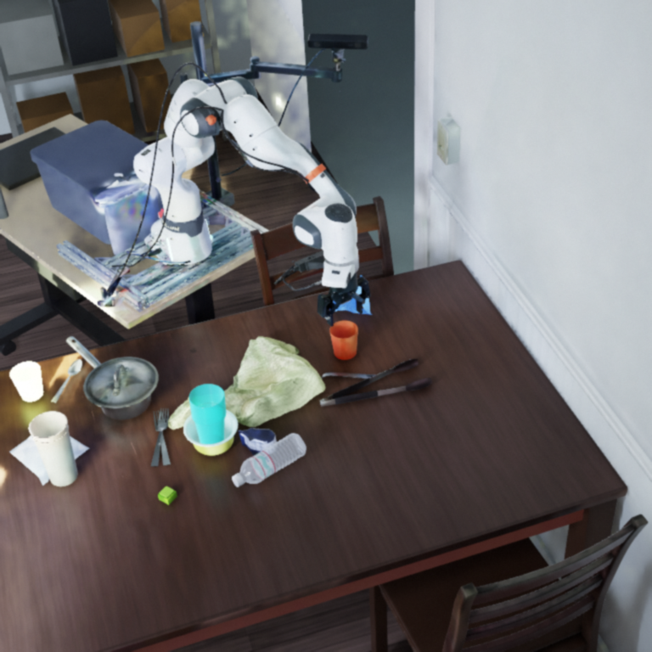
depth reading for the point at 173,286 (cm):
315
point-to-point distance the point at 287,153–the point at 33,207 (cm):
123
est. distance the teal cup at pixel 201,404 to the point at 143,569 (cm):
44
